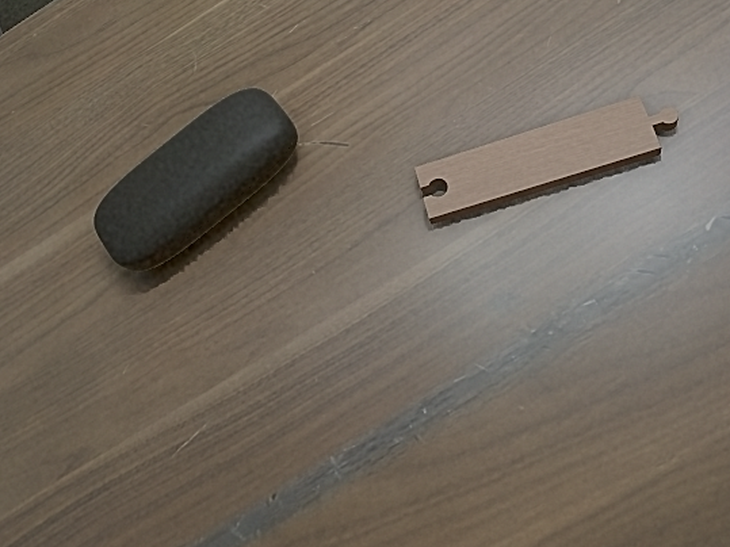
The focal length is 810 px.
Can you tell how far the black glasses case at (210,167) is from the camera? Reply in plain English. About 544 millimetres from the camera.
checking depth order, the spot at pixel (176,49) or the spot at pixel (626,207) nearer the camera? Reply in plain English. The spot at pixel (626,207) is in front.
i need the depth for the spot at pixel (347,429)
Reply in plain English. About 515 millimetres.
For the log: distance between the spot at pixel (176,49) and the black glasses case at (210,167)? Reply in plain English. approx 149 millimetres
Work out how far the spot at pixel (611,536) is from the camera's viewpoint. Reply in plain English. 462 millimetres, roughly.
